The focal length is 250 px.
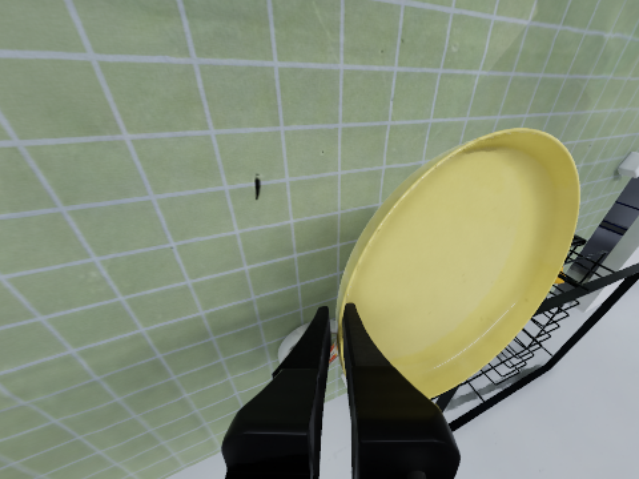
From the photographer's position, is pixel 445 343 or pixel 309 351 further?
pixel 445 343

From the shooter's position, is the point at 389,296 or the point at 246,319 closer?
the point at 389,296

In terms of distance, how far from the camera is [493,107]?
0.799 feet

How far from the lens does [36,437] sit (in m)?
0.255

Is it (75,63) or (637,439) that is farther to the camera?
(637,439)

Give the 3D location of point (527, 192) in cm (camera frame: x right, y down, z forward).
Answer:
(13.9, -3.1, 15.1)

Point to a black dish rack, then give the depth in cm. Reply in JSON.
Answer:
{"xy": [569, 297], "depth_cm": 26.8}

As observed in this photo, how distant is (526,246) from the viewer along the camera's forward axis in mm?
175

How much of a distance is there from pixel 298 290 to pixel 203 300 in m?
0.093

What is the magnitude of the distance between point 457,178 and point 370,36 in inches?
5.08

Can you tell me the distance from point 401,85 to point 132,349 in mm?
331

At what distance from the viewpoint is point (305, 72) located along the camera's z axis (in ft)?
0.572

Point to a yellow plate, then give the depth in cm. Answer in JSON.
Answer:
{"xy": [434, 253], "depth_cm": 14.3}

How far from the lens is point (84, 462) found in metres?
0.295

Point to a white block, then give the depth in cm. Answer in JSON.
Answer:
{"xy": [634, 164], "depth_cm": 38.7}

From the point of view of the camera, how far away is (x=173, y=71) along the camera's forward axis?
0.505ft

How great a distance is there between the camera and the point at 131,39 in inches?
5.60

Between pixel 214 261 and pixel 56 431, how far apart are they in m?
0.230

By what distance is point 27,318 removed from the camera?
0.198m

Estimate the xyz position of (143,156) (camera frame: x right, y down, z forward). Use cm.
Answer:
(-11.0, -5.2, 17.0)
